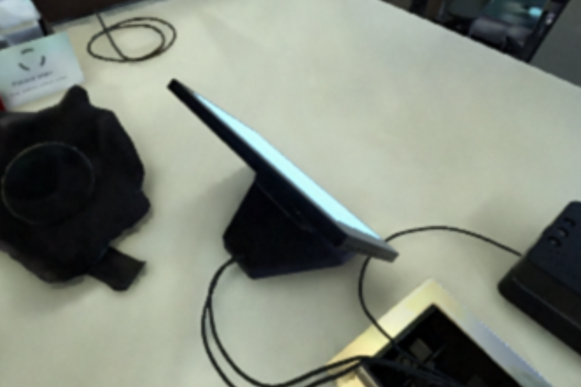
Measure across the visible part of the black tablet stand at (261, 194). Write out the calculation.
Real size ≈ 12.7 cm
Edge pixels: (222, 241), (290, 161)
Size in the image = √((290 − 222)² + (241 − 161)²) = 105 px
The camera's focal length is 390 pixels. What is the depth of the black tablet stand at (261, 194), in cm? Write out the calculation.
Distance = focal length × real size ÷ size in the image = 390 × 12.7 ÷ 105 = 47.2 cm
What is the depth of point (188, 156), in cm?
61.0
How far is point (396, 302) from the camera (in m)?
0.430
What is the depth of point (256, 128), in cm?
65.2
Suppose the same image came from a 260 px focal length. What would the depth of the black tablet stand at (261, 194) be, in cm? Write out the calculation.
Distance = focal length × real size ÷ size in the image = 260 × 12.7 ÷ 105 = 31.4 cm
